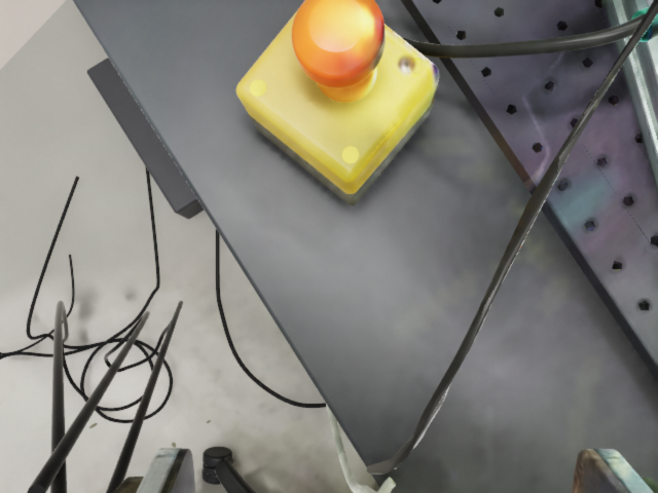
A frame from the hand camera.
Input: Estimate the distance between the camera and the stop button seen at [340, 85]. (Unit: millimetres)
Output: Depth: 205 millimeters.
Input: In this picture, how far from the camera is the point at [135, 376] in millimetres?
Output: Looks like 1058 millimeters.
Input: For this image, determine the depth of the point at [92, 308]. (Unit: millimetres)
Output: The camera is 1072 millimeters from the point at [92, 308].
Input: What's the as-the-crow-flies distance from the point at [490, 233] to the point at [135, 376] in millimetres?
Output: My estimate is 974 millimeters.
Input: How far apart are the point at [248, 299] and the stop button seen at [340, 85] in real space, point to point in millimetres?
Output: Somewhere around 904 millimeters.
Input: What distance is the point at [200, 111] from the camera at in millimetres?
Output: The depth is 285 millimeters.
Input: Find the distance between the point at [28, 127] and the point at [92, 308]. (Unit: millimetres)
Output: They're about 436 millimeters apart.
